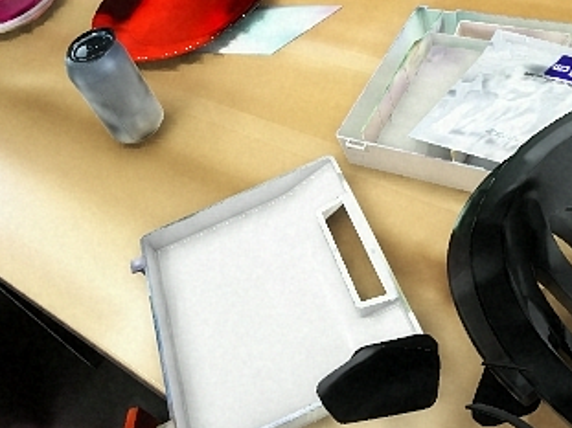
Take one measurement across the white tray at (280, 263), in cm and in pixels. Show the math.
True size ~ 20.0 cm
Edges: (160, 360), (384, 256)
Size in the image = sqrt((384 - 160)**2 + (360 - 256)**2) = 247 px
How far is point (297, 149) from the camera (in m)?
0.698
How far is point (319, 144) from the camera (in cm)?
69.5
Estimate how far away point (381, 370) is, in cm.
40.5
